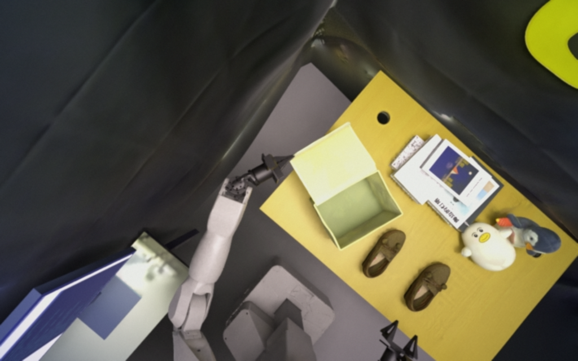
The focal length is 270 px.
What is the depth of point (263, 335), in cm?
143.1
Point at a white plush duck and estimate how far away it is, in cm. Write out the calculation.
Pixel: (489, 256)
Opposite edges: (483, 268), (492, 226)
Size in pixels = sqrt((492 - 483)^2 + (268 - 226)^2) = 43 px
Actual size ≈ 17.3 cm
Distance from the camera = focal length * actual size / size in pixels = 270 * 17.3 / 43 = 108.6 cm
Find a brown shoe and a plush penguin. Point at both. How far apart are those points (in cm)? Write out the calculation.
Brown shoe: at (417, 302), depth ≈ 110.0 cm
Plush penguin: at (520, 228), depth ≈ 101.8 cm
Difference in the image plane ≈ 48.0 cm
Depth difference = 110.0 - 101.8 = 8.2 cm
Straight-line distance = sqrt(difference in the image plane^2 + depth difference^2) = sqrt(48.0^2 + 8.2^2) = 48.7 cm
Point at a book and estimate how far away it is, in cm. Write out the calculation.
Pixel: (443, 170)
Opposite edges: (431, 152), (479, 191)
Size in pixels = sqrt((479 - 431)^2 + (191 - 152)^2) = 62 px
Actual size ≈ 23.8 cm
Distance from the camera = focal length * actual size / size in pixels = 270 * 23.8 / 62 = 103.6 cm
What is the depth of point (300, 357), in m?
1.086
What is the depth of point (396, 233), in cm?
108.0
